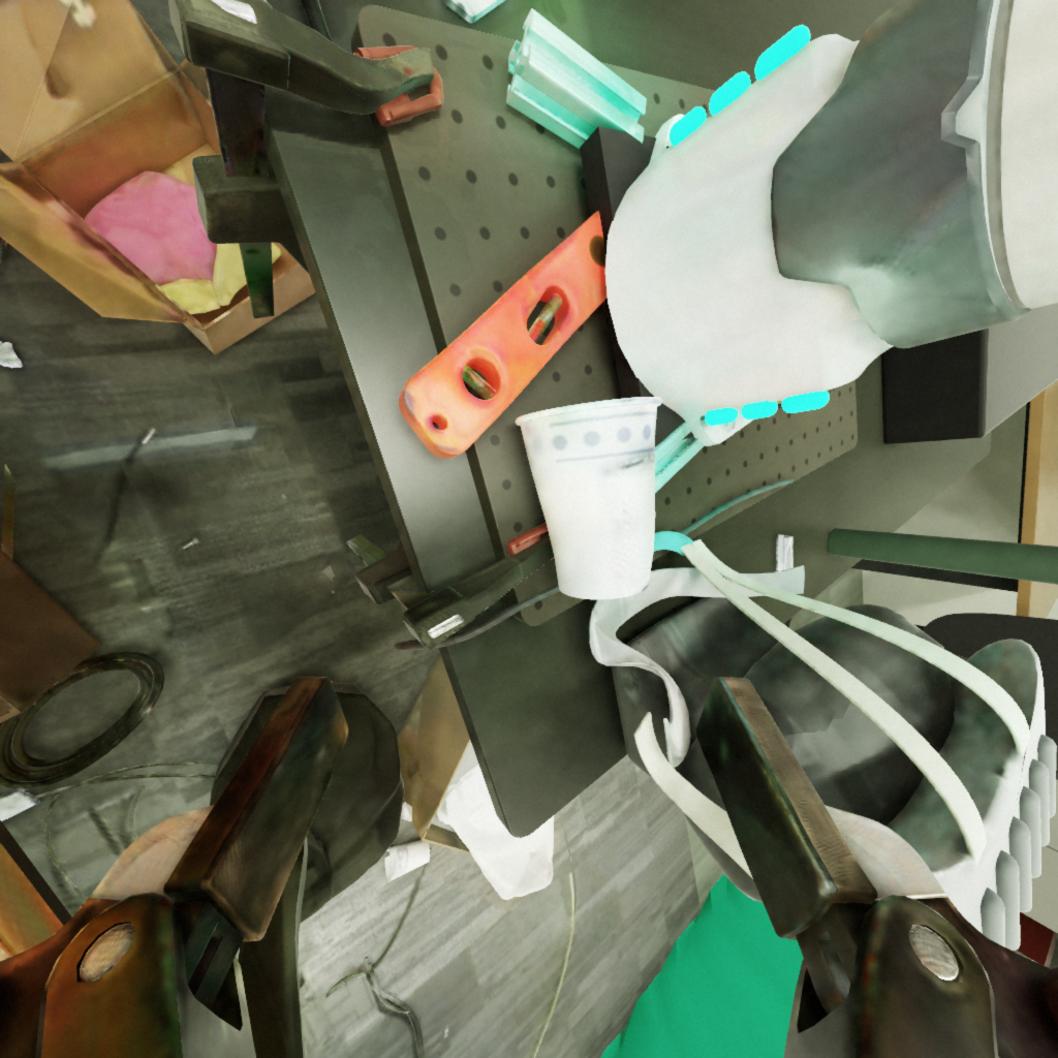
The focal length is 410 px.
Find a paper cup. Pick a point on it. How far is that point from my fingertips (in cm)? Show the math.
Where the fingertips would meet: pixel (523, 660), depth: about 10.6 cm
Paper cup: pixel (601, 447), depth: about 18.0 cm
Ahead = object depth - fingertip depth = 18.0 - 10.6 = 7.4 cm
Right of the fingertips: about 3.4 cm
Down from the fingertips: about -7.0 cm
Distance = sqrt(ahead^2 + right^2 + down^2) = sqrt(7.4^2 + 3.4^2 + (-7.0)^2) = 10.7 cm
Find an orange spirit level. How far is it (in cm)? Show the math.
Location: (500, 339)
Opposite edges: (491, 305), (544, 364)
Size in the image = sqrt((544 - 491)^2 + (364 - 305)^2) = 79 px
True size: about 3.9 cm
Depth = focal length * true size / size in the image = 410 * 3.9 / 79 = 20.2 cm
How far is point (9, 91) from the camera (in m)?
0.489
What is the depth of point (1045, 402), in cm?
116.3
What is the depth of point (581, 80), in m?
0.210
